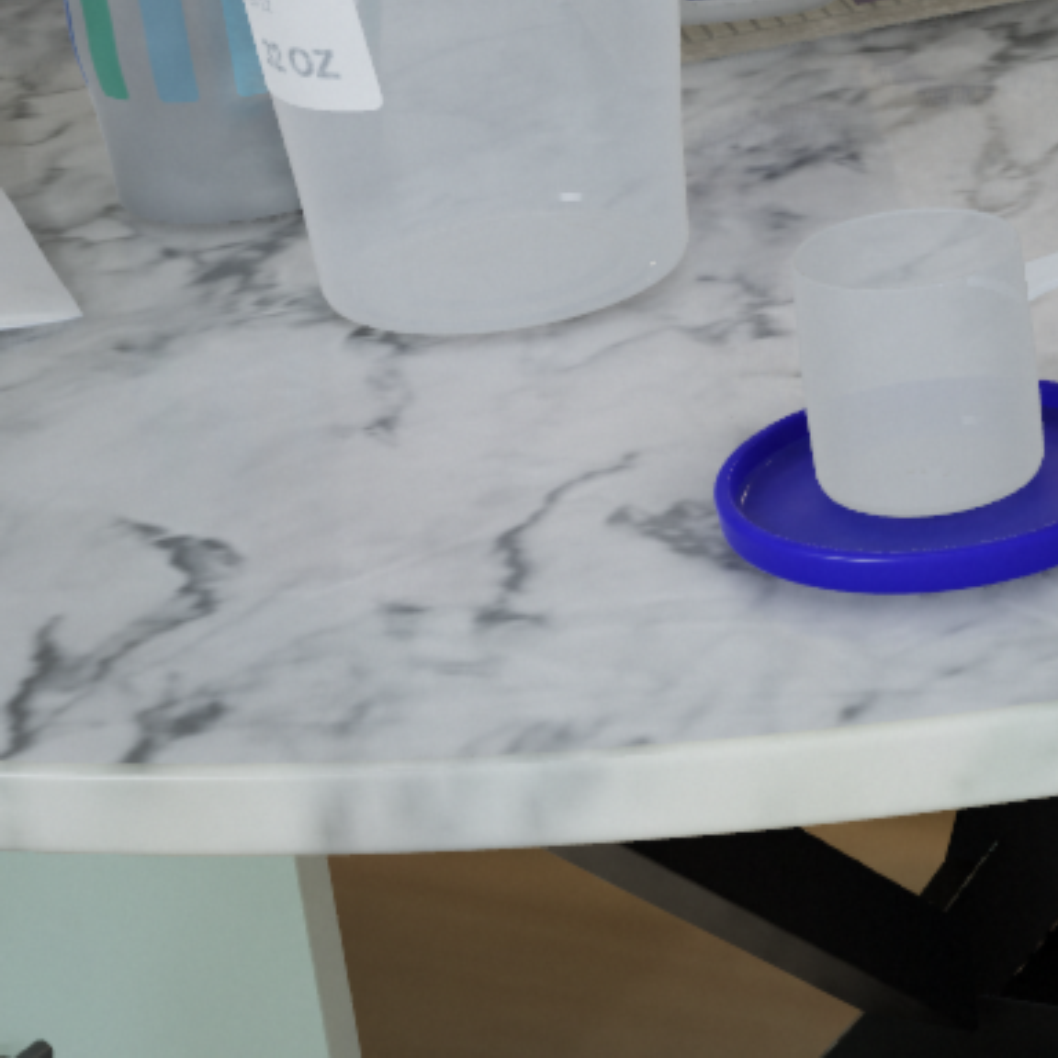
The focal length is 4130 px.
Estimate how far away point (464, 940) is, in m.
2.139
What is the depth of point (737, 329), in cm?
90.0
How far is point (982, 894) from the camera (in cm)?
128.1
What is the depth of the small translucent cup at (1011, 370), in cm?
79.8
